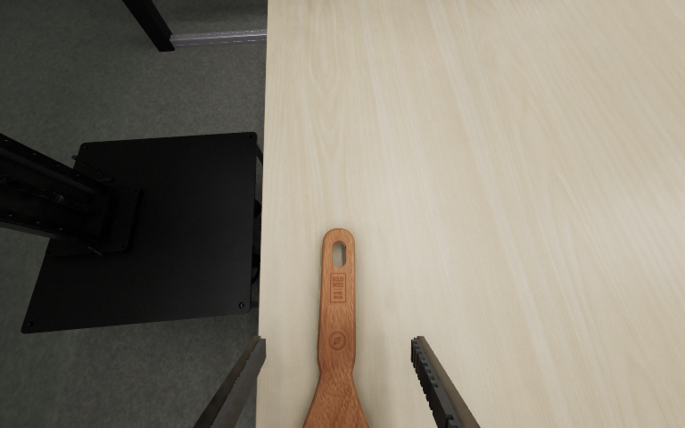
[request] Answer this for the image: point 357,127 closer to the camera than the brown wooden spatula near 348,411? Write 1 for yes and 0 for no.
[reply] 0
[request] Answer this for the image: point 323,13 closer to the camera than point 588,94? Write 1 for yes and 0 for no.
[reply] 0
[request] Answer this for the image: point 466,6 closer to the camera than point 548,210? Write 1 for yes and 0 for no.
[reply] 0
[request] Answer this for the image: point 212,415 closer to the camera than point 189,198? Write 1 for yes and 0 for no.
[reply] 1
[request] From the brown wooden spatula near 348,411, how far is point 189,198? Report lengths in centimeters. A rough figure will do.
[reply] 66cm
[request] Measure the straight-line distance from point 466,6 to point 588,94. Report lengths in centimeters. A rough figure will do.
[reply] 17cm
